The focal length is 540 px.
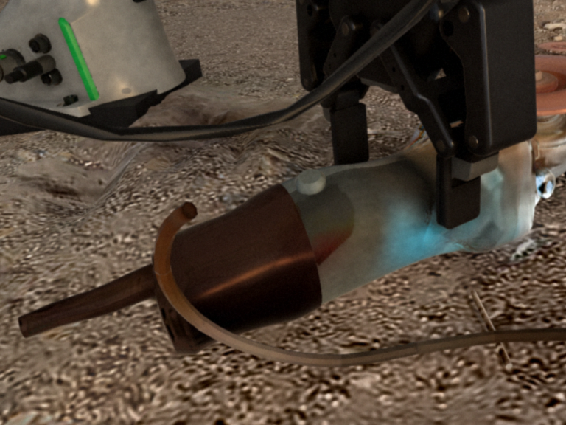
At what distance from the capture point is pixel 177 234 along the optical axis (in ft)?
0.867

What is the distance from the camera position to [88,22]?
0.498 m

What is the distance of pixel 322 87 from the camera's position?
7.13 inches

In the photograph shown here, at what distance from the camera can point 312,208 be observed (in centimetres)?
26.3

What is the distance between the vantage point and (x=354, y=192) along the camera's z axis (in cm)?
26.7

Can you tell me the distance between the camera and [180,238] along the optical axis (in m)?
0.259

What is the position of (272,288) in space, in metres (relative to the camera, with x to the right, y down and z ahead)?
(-0.005, 0.035, 0.251)

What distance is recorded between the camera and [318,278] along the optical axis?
25.9 cm

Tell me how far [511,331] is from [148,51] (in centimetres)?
43.4

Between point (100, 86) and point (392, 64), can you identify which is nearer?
point (392, 64)

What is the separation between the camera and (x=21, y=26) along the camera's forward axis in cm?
51.3

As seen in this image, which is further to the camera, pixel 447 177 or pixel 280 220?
pixel 280 220

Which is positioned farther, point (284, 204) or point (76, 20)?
point (76, 20)

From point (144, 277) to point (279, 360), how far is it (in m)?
0.074

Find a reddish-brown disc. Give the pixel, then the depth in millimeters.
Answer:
(547, 46), 657 millimeters

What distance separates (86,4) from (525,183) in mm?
411

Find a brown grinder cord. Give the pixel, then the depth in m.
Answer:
[179, 215], 0.175 m

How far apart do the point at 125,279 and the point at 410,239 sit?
142 mm

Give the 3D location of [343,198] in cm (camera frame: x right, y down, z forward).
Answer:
(3.0, -0.7, 26.5)
